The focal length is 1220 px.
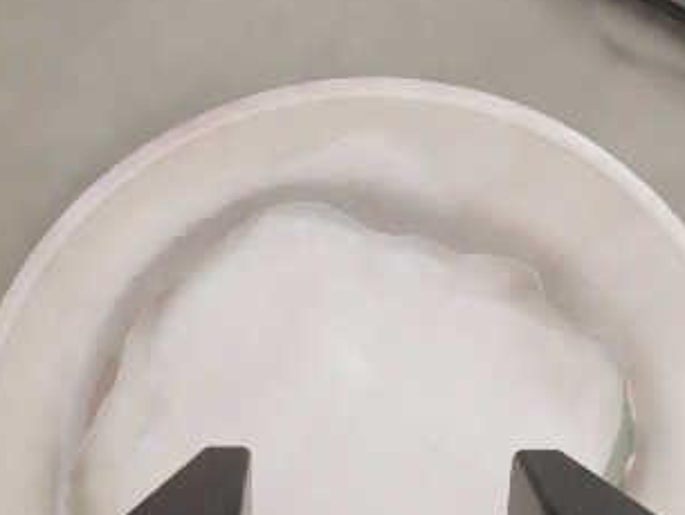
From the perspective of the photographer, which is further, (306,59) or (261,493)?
(306,59)

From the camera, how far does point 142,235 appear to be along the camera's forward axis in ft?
0.64

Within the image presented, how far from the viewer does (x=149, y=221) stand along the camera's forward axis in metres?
0.19

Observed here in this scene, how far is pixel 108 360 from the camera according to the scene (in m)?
0.22

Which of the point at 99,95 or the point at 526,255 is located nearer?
the point at 526,255

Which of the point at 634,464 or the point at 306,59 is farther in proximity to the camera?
the point at 306,59

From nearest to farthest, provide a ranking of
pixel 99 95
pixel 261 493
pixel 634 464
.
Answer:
pixel 261 493
pixel 634 464
pixel 99 95

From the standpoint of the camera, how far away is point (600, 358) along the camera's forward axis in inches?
7.87

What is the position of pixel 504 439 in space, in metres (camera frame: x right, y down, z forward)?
(0.025, 0.029, 0.192)

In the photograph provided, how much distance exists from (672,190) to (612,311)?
62mm

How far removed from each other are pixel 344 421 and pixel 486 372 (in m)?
0.02

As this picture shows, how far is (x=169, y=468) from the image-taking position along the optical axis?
192 mm

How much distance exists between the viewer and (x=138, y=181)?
0.18m

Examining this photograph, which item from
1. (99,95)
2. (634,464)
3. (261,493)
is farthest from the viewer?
(99,95)

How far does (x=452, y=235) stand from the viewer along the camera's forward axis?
22.9 cm

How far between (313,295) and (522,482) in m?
0.10

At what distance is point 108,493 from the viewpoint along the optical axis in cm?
19.4

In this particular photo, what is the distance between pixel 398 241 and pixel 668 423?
54 mm

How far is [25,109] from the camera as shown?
0.842 ft

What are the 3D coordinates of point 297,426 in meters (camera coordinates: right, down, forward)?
(-0.007, 0.027, 0.191)

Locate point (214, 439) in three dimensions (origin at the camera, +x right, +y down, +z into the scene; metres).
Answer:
(-0.020, 0.029, 0.193)

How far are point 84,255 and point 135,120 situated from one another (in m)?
0.08

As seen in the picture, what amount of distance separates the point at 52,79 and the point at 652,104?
4.99 inches
